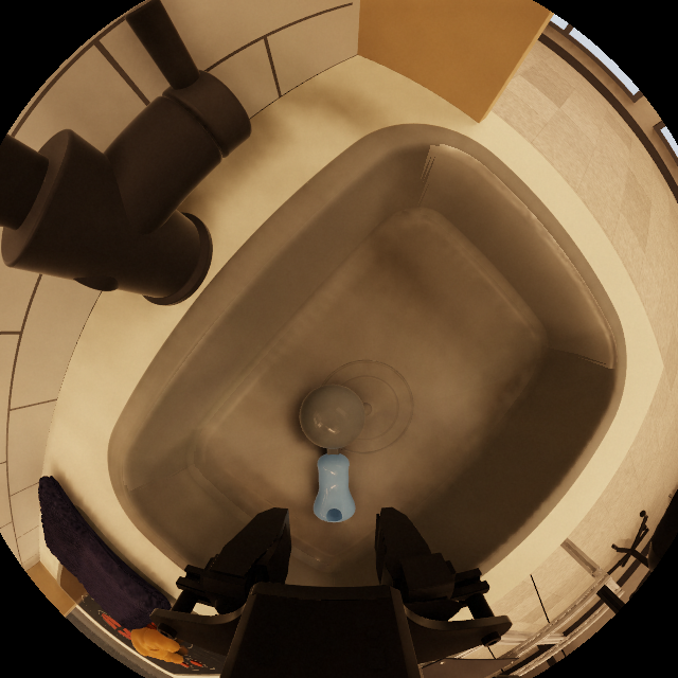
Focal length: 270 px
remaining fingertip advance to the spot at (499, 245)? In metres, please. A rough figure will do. 0.02 m.
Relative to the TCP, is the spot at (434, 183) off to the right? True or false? True.
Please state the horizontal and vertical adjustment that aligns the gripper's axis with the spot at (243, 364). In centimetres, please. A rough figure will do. Left by 5 cm, then up by 7 cm.
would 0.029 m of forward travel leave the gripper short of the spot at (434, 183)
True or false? False.
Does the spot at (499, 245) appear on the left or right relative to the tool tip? Right.
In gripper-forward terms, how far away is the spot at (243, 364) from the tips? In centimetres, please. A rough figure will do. 4 cm.
